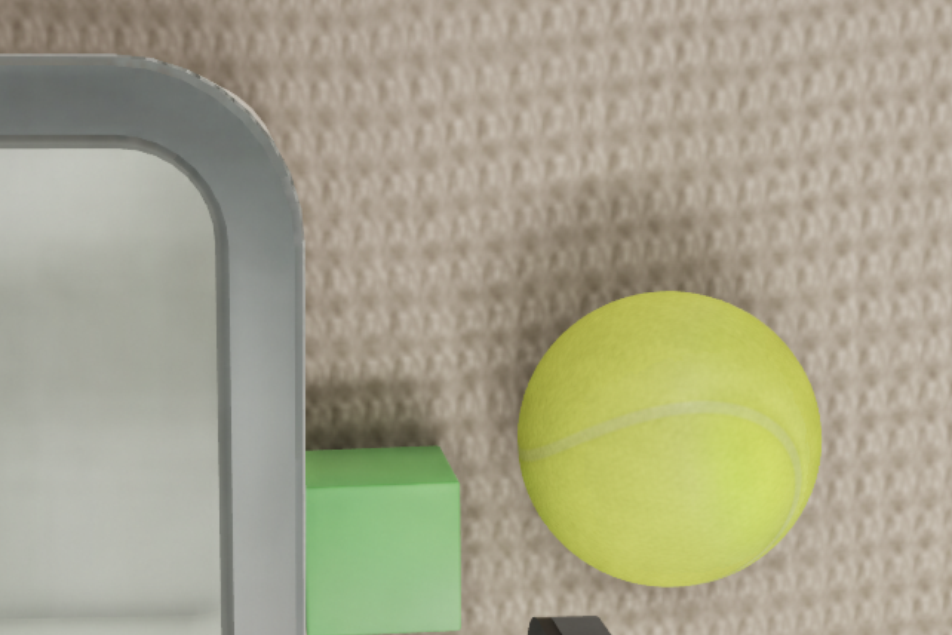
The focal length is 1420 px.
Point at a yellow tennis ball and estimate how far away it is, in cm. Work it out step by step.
Pixel: (613, 448)
Edges: (517, 439), (821, 439)
Apparent size = 821 − 517 = 304 px
Actual size ≈ 6.4 cm
Distance from the camera = focal length × actual size ÷ apparent size = 1420 × 6.4 ÷ 304 = 29.9 cm
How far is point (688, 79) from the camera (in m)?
0.339
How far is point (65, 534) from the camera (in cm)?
35.2
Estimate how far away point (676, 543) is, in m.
0.298
